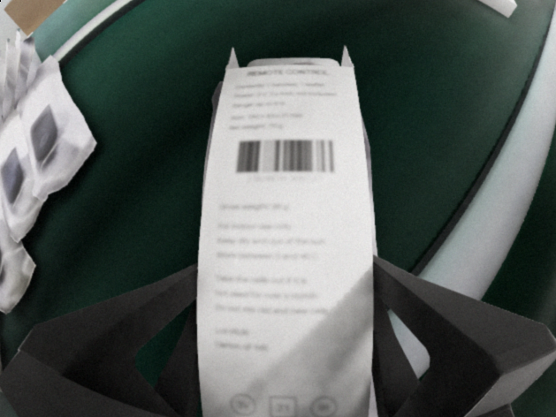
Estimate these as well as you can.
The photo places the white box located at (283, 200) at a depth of 88mm.
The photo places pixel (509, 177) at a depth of 120mm.
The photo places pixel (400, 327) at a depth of 107mm.
